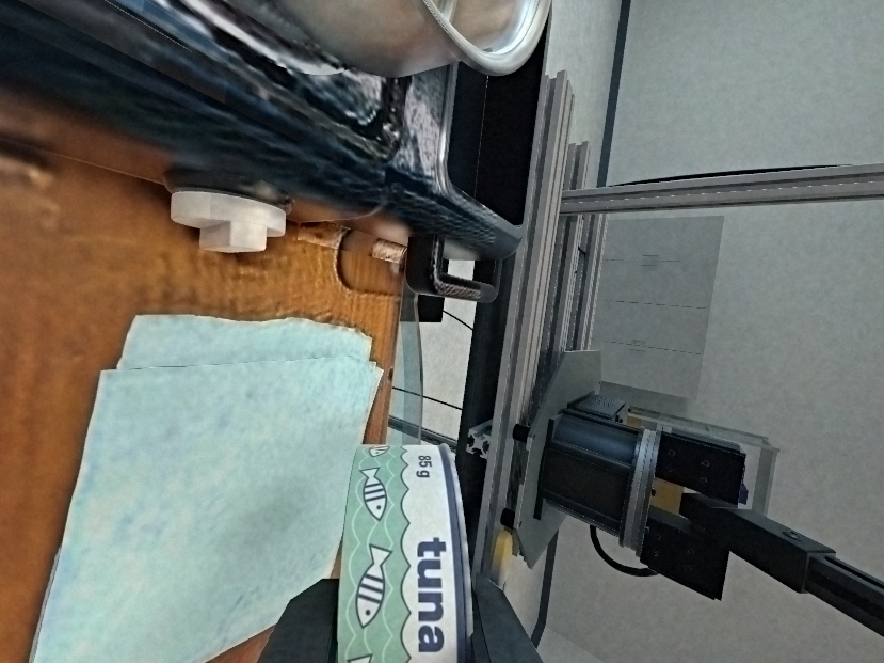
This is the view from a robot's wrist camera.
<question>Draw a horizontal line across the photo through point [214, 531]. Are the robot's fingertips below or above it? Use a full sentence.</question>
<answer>In the photo, the robot's fingertips are below point [214, 531].</answer>
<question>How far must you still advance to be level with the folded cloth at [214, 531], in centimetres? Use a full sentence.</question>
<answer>Looking down the gripper's axis, the fingertips are behind the folded cloth at [214, 531] by 2.4 centimetres.</answer>
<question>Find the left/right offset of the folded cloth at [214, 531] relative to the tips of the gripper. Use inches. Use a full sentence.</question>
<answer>The left/right gap between the gripper fingers and the folded cloth at [214, 531] measures 2.4 inches left.</answer>
